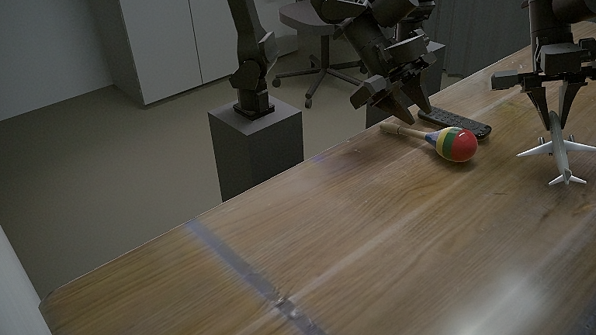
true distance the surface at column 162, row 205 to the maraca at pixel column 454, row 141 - 163.3 cm
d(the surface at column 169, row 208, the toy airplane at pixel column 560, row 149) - 172.0 cm
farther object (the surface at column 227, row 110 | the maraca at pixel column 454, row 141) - the surface at column 227, row 110
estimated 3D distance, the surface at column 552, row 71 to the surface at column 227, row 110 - 60.6 cm
